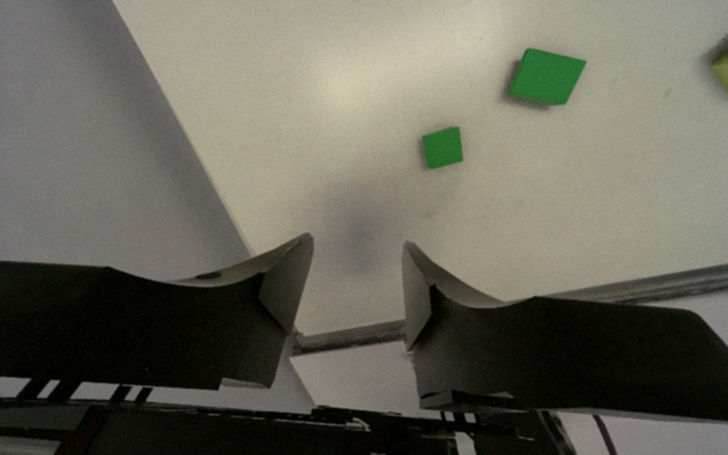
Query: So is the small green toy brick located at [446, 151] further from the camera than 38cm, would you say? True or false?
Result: false
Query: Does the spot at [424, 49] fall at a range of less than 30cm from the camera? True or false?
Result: true
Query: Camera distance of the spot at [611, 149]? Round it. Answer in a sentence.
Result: The distance from the camera to the spot at [611, 149] is 24cm.
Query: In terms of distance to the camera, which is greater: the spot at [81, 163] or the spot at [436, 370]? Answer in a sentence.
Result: Given the spot at [81, 163] and the spot at [436, 370], the farther one from the lens is the spot at [81, 163].
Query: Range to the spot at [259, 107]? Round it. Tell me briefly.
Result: The scene depth at the spot at [259, 107] is 25cm.
